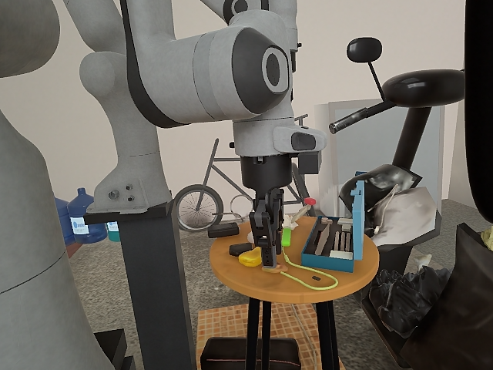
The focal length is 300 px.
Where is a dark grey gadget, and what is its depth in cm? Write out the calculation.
Pixel: (216, 229)
Opposite edges: (207, 232), (239, 228)
Apparent size = √((239 - 207)² + (232 - 228)²) = 32 px
Real size ≈ 6.7 cm
Depth = focal length × real size / apparent size = 300 × 6.7 / 32 = 62.8 cm
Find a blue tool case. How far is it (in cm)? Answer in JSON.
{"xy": [313, 242], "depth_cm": 53.4}
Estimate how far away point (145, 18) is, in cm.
32.2
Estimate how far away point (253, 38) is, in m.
0.290
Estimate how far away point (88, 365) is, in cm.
24.2
